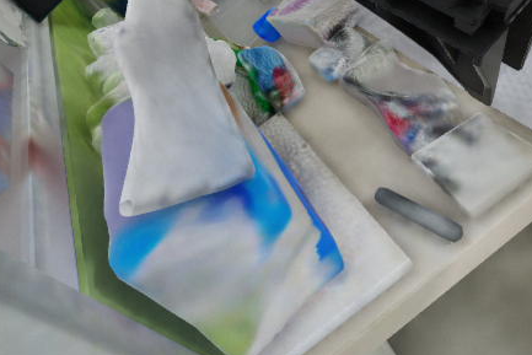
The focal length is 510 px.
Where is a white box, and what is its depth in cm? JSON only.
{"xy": [498, 166], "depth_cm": 30.9}
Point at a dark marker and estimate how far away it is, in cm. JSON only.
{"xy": [399, 206], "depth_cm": 32.5}
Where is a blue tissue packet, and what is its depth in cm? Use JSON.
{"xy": [213, 236], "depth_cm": 23.8}
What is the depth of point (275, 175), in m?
0.281
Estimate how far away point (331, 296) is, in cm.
30.9
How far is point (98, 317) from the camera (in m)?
0.221
